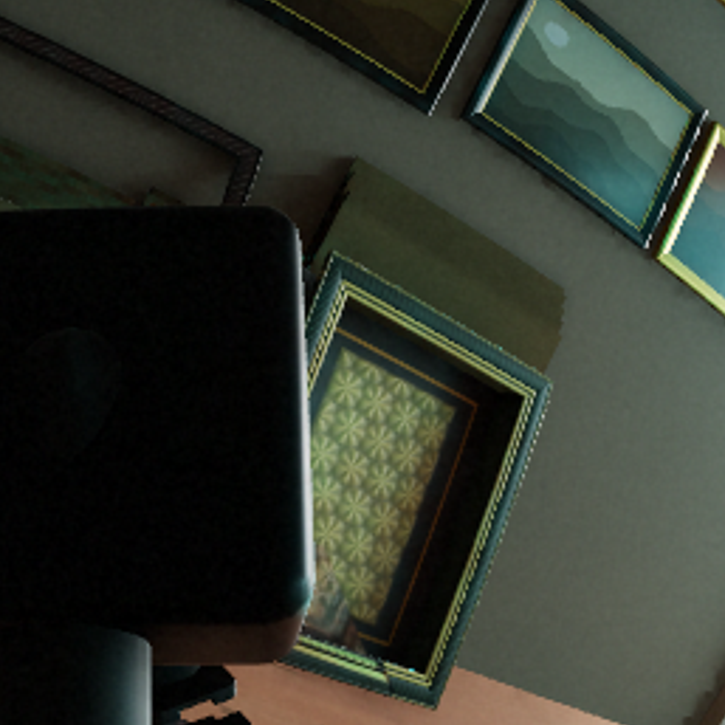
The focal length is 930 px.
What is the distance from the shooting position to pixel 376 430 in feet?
4.854

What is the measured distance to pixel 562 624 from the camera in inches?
73.73

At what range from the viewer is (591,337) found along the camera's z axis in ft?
5.747

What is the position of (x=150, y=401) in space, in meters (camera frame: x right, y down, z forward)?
(-0.018, 0.003, 0.077)

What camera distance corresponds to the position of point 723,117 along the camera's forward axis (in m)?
1.787

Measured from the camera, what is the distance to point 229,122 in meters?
1.413

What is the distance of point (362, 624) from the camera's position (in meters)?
1.463

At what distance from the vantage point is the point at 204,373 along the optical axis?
0.259ft

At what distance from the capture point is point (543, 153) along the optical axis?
1.630 metres

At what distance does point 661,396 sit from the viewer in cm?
185.1

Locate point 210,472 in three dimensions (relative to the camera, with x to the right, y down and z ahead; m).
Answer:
(-0.012, 0.009, 0.074)

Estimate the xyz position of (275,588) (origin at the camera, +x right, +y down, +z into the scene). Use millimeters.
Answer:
(-7, 18, 71)
